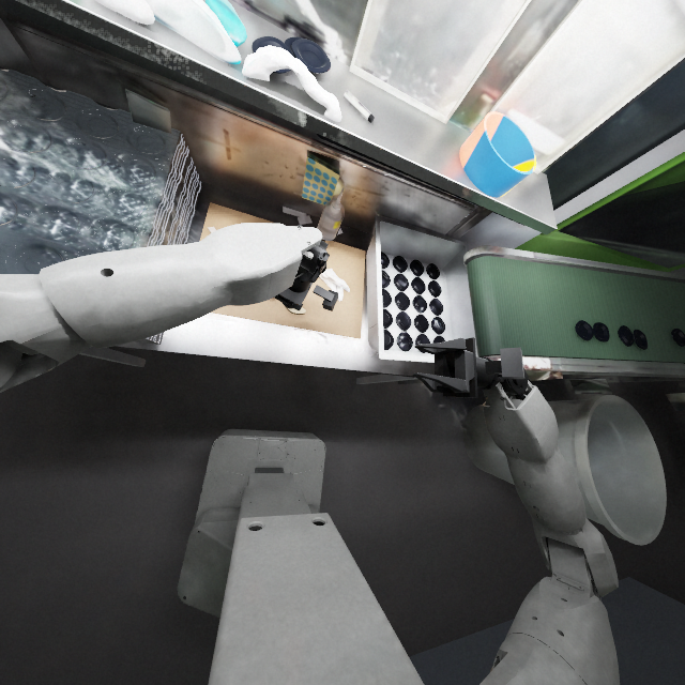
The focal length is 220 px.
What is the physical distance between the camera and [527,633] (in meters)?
0.329

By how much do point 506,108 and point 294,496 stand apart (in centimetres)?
108.2

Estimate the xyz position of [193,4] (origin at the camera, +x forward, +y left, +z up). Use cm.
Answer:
(27.7, 18.5, 41.8)

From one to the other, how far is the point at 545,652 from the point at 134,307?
68.2 cm

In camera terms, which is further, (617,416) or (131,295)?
(617,416)

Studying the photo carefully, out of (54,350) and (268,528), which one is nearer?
(54,350)

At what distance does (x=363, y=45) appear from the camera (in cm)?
37.7

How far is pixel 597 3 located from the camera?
32.6 cm

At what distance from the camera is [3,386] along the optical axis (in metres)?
0.233

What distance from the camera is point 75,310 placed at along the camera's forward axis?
0.733 ft

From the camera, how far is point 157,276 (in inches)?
10.09

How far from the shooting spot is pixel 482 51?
1.235ft

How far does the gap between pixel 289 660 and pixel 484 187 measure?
0.740 m

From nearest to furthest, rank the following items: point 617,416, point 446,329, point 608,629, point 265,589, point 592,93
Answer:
point 265,589, point 608,629, point 592,93, point 446,329, point 617,416

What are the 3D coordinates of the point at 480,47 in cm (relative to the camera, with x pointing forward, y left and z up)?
(37.2, -22.9, 49.1)

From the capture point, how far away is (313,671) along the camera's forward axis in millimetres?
200

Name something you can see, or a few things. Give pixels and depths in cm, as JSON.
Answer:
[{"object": "multicoloured tape roll", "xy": [495, 158], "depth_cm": 41.3}, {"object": "white parts bin", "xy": [419, 244], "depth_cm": 81.0}]

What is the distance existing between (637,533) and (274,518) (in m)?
1.713
